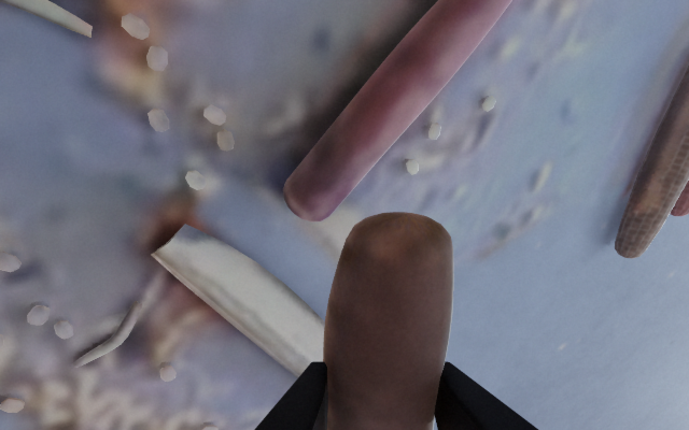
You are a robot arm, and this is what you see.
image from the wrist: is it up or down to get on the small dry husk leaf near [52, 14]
The answer is up.
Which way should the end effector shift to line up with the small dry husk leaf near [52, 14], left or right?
Left for the small dry husk leaf near [52, 14].
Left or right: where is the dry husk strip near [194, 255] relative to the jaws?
From what I can see, left.
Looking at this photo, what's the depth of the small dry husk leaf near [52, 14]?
About 0.112 m from the camera.
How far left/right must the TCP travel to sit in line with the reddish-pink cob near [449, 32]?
From here, 0.038 m right.
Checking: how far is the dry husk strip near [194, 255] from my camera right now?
About 0.147 m from the camera.
